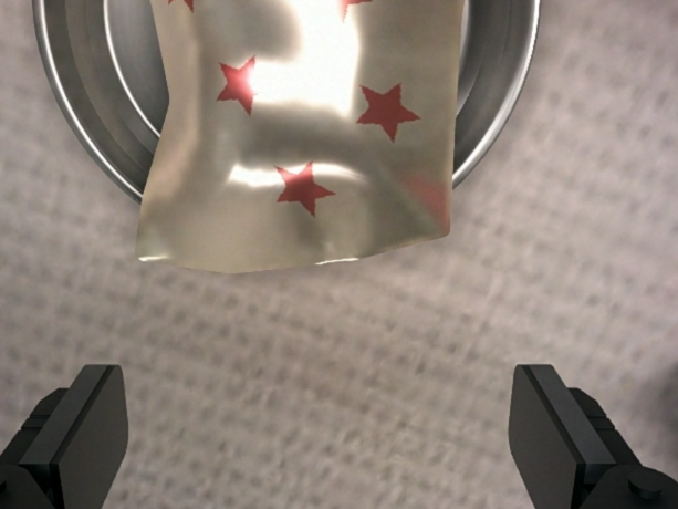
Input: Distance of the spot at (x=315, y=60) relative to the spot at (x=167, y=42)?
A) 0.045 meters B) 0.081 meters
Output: A
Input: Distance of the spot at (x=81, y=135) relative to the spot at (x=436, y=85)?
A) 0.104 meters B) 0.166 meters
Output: A
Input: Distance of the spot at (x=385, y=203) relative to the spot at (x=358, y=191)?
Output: 0.009 meters
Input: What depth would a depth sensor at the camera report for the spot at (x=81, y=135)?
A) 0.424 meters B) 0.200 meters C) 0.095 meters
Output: B
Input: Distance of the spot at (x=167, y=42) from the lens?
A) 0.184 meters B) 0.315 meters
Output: A
